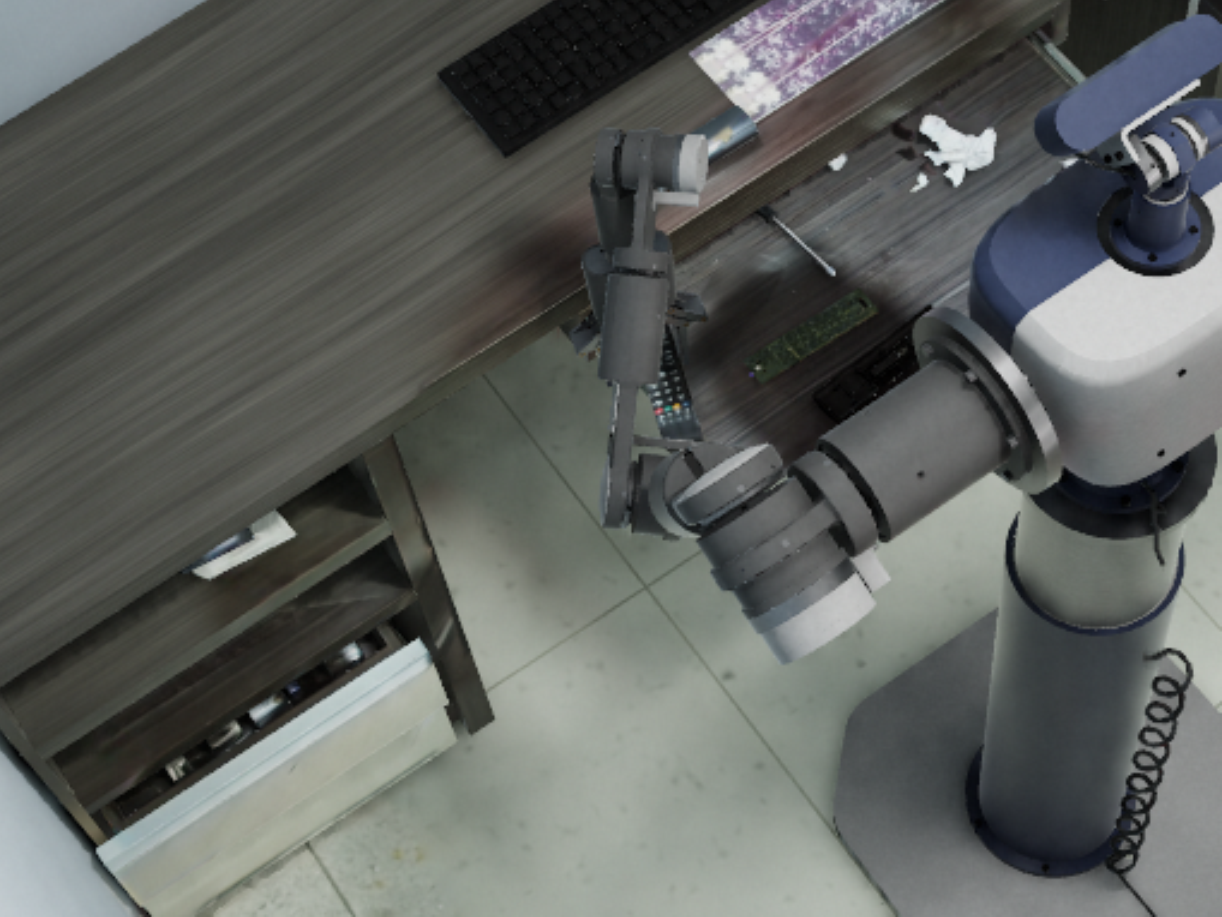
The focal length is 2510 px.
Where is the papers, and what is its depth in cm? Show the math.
Location: (270, 529)
Edge pixels: (196, 575), (285, 522)
Apparent size = √((285 - 196)² + (575 - 522)²) = 104 px
True size ≈ 11.6 cm
Distance = focal length · true size / apparent size = 2510 · 11.6 / 104 = 280.0 cm
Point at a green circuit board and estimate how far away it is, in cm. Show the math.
Location: (819, 330)
Edge pixels: (749, 374), (868, 299)
Apparent size = √((868 - 749)² + (374 - 299)²) = 141 px
True size ≈ 15.8 cm
Distance = focal length · true size / apparent size = 2510 · 15.8 / 141 = 281.3 cm
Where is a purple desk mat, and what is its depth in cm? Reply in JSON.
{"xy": [779, 51], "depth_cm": 278.8}
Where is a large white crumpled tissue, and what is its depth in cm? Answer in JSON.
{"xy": [951, 147], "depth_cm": 280.3}
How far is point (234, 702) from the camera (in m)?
2.957
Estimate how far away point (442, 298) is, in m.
2.706
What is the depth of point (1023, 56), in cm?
287.2
